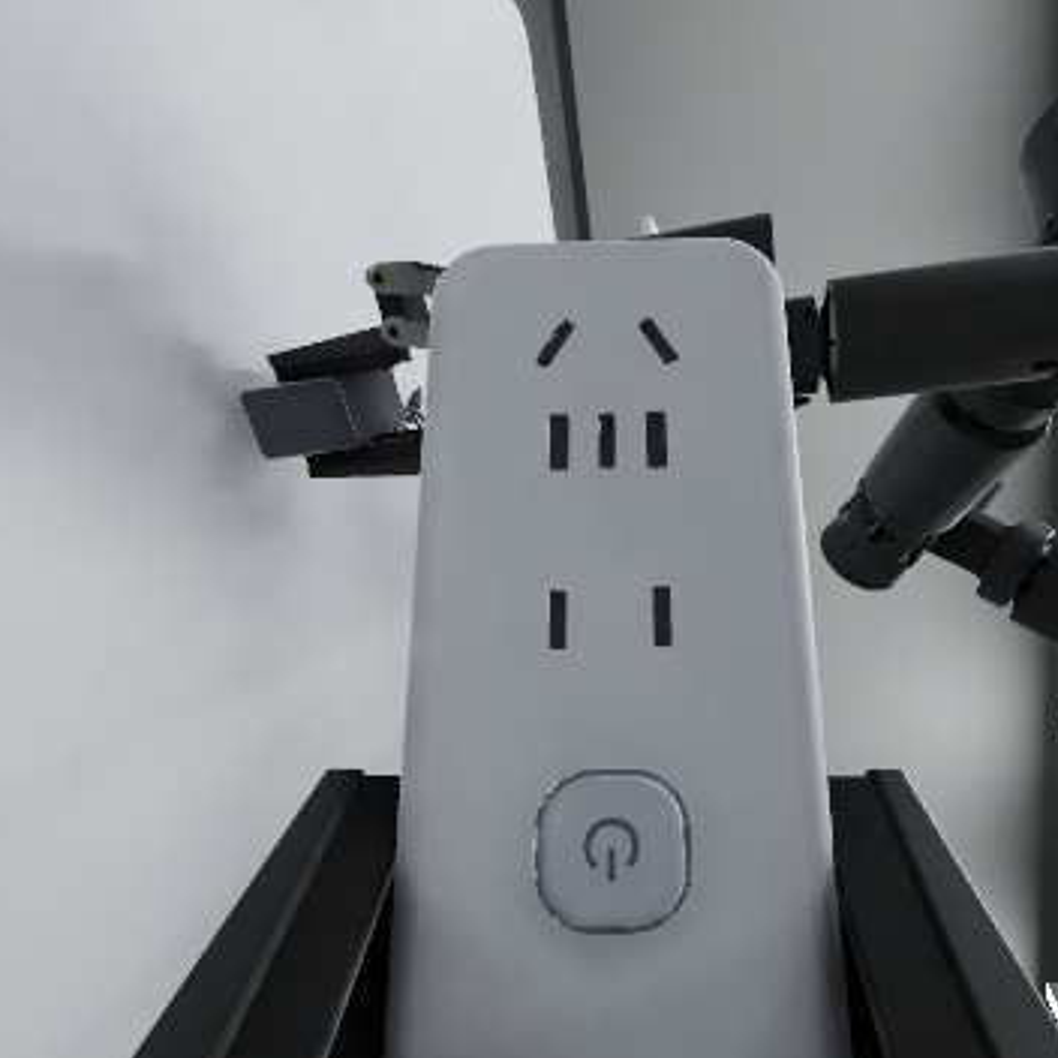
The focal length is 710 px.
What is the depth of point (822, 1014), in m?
0.074
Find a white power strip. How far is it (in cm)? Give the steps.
Location: (575, 731)
Edges: (403, 727), (823, 727)
Size in pixels = 823 − 403 = 420 px
Actual size ≈ 4.9 cm
Distance from the camera = focal length × actual size / size in pixels = 710 × 4.9 / 420 = 8.3 cm
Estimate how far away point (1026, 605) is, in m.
0.482
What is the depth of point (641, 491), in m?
0.090
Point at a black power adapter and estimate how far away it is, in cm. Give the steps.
Location: (281, 413)
Edges: (250, 423), (402, 400)
Size in pixels = √((402 − 250)² + (423 − 400)²) = 154 px
Actual size ≈ 6.9 cm
Distance from the camera = focal length × actual size / size in pixels = 710 × 6.9 / 154 = 31.8 cm
